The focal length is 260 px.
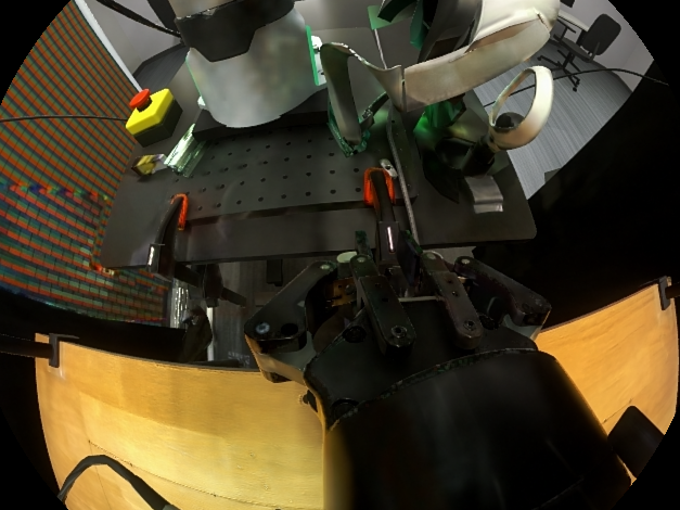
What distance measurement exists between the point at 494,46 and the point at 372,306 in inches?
6.24

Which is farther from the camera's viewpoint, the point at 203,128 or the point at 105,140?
the point at 105,140

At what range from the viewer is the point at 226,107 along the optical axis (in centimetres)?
22.8

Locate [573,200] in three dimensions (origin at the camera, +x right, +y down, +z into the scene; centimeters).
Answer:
(60.8, -14.4, 46.0)

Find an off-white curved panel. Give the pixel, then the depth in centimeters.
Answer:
(466,49), 10.3 centimeters

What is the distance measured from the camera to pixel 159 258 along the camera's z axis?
208mm

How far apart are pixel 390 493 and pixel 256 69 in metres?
0.29

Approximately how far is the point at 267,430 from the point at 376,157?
0.29m

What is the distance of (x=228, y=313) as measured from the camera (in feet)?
3.55

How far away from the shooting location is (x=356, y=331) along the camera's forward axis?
0.296 feet

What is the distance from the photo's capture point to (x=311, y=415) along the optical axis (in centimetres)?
18.4

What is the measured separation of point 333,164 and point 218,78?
15.7cm

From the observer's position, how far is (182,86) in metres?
0.39

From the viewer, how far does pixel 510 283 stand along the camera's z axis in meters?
0.10

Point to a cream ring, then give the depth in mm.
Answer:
(510,138), 169 mm

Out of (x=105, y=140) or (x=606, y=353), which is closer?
(x=606, y=353)

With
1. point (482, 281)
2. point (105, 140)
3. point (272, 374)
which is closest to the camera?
point (272, 374)

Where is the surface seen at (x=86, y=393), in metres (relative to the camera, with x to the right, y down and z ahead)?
(-0.347, 0.188, 0.186)

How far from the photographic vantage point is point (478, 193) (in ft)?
0.81
